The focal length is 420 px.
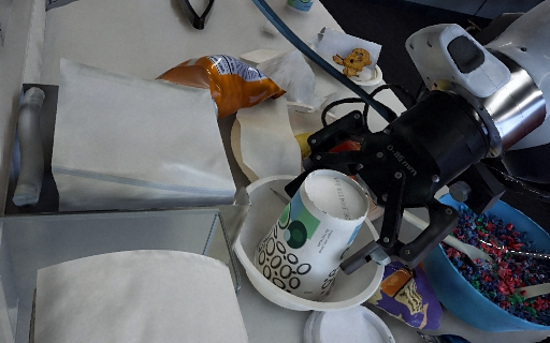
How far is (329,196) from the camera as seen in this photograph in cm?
36.2

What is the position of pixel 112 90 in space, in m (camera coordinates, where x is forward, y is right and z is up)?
(0.340, -0.131, 0.065)

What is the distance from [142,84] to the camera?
0.361 meters

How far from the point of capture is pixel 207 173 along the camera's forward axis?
323mm

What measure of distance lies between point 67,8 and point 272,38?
1.164ft

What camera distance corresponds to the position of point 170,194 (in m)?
0.305

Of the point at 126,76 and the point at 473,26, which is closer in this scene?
the point at 126,76

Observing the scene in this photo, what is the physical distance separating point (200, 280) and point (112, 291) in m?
0.036

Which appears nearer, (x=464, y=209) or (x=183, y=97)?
(x=183, y=97)

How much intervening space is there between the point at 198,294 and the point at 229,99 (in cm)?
37.9

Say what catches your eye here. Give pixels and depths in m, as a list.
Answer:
- napkin [141, 131]: 0.325 m
- orange snack packet [250, 85]: 0.554 m

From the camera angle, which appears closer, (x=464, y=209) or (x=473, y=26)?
(x=464, y=209)

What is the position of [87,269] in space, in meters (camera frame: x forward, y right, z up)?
(0.156, -0.069, -0.036)

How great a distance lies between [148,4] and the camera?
0.755m

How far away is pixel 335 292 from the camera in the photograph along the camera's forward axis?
42.0cm

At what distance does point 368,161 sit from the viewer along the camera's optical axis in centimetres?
38.0

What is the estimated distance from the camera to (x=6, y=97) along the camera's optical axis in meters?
0.340

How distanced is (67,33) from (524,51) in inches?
22.90
